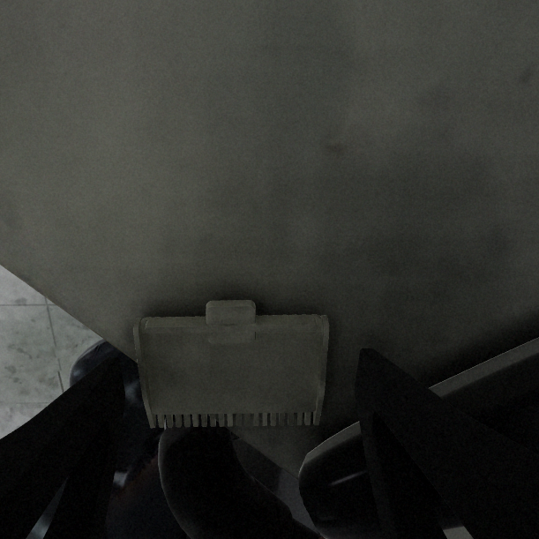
Pointing the fingers straight at the spot at (x=334, y=273) calls for a shift of 2.4 centimetres to the right and 2.0 centimetres up.
For alignment with the spot at (x=36, y=233), the direction of travel is left.
In the gripper's forward direction, the gap from the tips to the spot at (x=334, y=273) measures 1.3 centimetres.
